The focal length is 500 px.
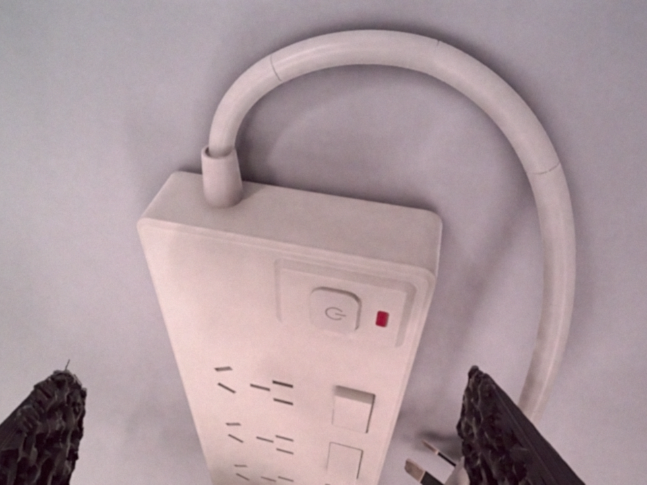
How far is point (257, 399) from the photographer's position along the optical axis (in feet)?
0.634

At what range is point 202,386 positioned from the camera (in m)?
0.197

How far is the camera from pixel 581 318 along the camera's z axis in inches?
6.48

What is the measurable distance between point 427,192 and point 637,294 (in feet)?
0.229

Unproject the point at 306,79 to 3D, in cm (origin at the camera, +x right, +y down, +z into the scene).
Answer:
(-0.4, -4.2, 12.9)

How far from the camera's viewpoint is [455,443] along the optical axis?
23.5cm

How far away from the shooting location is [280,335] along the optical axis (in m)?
0.160

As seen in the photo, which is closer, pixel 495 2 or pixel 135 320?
pixel 495 2

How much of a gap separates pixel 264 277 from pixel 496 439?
7.2 cm

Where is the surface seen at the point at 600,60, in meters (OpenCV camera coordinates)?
(0.060, -0.039, 0.112)

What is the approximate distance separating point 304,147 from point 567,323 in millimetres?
84

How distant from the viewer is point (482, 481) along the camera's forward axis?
0.360 ft

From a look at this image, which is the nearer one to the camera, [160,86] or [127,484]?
[160,86]

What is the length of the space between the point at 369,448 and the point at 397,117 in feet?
0.437

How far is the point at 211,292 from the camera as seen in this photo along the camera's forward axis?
0.153 m

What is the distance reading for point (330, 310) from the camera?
140mm

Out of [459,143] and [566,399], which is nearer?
[459,143]
